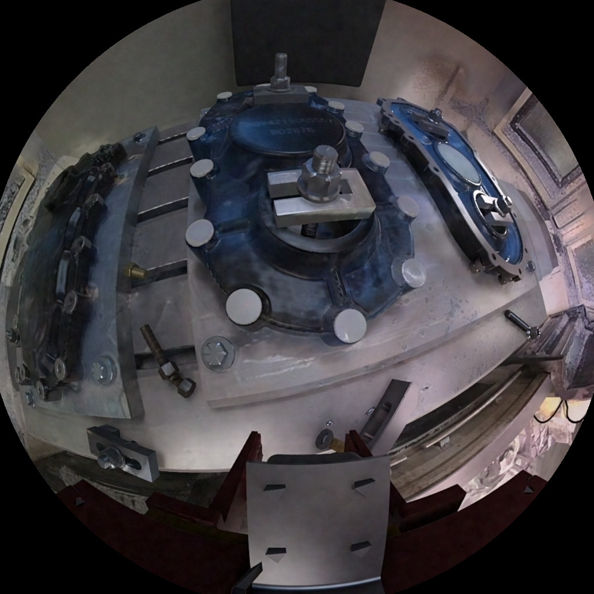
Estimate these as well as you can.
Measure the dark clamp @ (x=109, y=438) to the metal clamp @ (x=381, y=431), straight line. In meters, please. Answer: 0.283 m
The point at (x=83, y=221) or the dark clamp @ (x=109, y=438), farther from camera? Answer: the point at (x=83, y=221)
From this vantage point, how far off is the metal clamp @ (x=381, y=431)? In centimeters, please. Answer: 16.0 cm
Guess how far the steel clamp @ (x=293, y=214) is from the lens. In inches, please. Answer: 5.3 in
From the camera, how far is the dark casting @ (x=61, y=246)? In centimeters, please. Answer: 14.4 cm
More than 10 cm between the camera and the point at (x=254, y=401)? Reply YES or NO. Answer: YES
